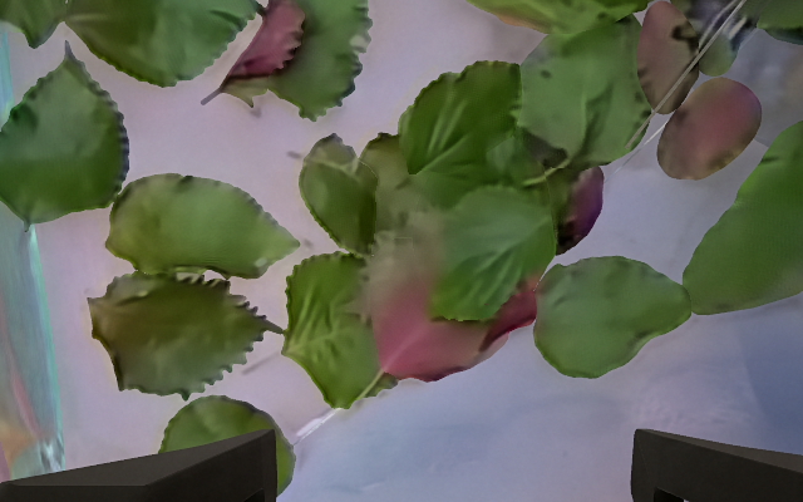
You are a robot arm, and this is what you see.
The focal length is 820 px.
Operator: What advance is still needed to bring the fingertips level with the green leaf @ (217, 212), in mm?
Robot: 206 mm
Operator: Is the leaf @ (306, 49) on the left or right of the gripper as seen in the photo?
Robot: Left
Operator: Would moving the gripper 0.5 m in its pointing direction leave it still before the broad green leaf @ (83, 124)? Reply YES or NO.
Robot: NO
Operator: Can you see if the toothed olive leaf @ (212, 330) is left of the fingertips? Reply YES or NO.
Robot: YES
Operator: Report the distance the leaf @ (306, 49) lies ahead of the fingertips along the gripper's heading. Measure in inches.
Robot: 9.9 in
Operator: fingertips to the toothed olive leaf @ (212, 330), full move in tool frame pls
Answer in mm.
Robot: 98 mm to the left, 45 mm down and 205 mm forward
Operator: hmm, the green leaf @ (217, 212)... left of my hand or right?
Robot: Left
